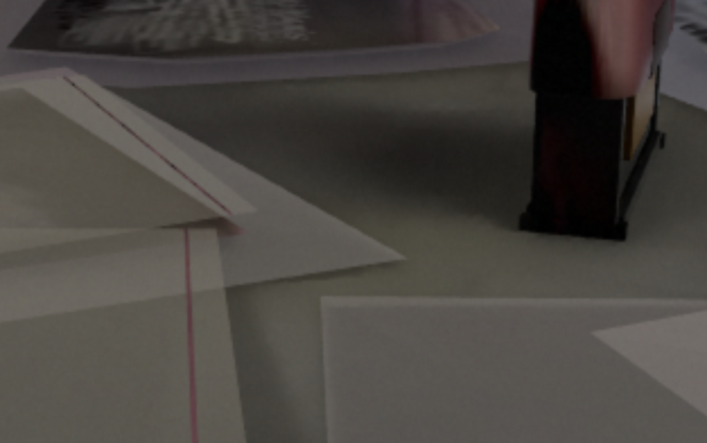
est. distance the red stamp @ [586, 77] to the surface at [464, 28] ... 19.7 centimeters
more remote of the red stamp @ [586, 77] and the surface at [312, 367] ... the red stamp @ [586, 77]
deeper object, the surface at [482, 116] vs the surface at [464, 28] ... the surface at [464, 28]
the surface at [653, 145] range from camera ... 39.0 centimeters
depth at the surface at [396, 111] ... 44.1 centimeters
